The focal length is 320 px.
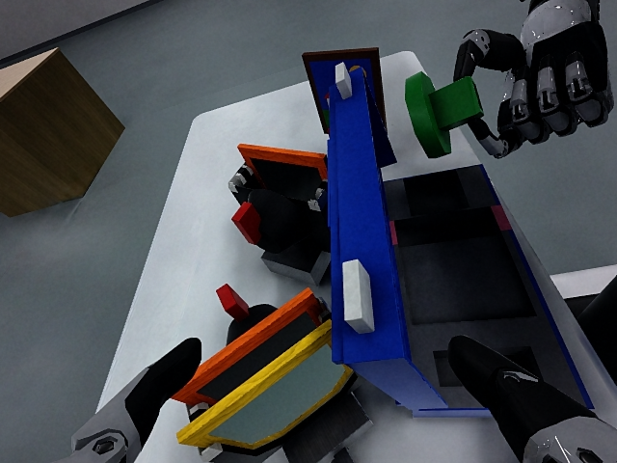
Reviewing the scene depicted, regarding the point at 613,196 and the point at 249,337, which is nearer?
the point at 249,337

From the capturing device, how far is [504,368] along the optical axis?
0.09 metres

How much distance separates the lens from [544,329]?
0.30 m

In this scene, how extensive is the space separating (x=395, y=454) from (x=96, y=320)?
1.73m

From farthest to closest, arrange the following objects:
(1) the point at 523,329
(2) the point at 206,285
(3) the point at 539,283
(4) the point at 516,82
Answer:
(2) the point at 206,285 > (3) the point at 539,283 > (1) the point at 523,329 > (4) the point at 516,82

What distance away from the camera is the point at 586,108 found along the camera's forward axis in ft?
0.78

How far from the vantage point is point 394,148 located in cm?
57.8

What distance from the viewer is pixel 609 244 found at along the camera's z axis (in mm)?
1123

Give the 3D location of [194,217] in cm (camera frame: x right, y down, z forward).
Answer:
(-22.3, -2.7, 61.9)

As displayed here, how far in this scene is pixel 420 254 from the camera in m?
0.40

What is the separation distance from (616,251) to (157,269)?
4.740 feet

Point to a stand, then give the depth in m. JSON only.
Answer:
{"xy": [330, 437], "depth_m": 0.300}

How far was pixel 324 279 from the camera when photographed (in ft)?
1.49

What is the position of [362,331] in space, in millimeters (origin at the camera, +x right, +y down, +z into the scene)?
(30, 54, 173)

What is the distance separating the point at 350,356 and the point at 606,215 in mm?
1500

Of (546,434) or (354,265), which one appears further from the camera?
(354,265)

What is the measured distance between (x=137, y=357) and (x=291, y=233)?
0.30m

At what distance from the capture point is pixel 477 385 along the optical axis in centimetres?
9.2
